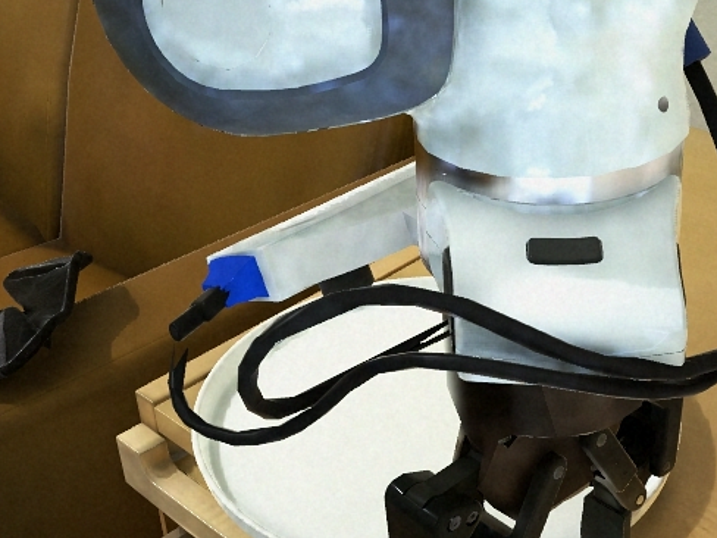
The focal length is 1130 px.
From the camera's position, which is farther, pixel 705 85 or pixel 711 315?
pixel 711 315

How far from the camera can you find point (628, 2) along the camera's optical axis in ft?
0.99

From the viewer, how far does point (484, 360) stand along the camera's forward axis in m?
0.30

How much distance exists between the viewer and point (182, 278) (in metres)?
0.86

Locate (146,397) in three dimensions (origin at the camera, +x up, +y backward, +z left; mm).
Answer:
(-75, -667, 125)

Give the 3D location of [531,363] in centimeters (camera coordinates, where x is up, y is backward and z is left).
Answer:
(-2.6, -30.5, -4.7)

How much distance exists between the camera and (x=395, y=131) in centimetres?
104.2

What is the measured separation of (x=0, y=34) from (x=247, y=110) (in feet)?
4.25

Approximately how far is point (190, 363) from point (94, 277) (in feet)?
2.31

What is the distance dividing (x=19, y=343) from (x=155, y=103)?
0.60m

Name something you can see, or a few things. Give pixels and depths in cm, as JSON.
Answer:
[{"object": "dark grey socks", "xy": [3, 354], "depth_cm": 73.5}]

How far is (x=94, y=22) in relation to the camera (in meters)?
1.36

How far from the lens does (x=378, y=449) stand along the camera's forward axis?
0.60 meters

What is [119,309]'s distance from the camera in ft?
2.71

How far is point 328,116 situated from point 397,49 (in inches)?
1.33

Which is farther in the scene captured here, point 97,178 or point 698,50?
point 97,178

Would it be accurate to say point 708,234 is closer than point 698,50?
No

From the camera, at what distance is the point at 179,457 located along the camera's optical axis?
682mm
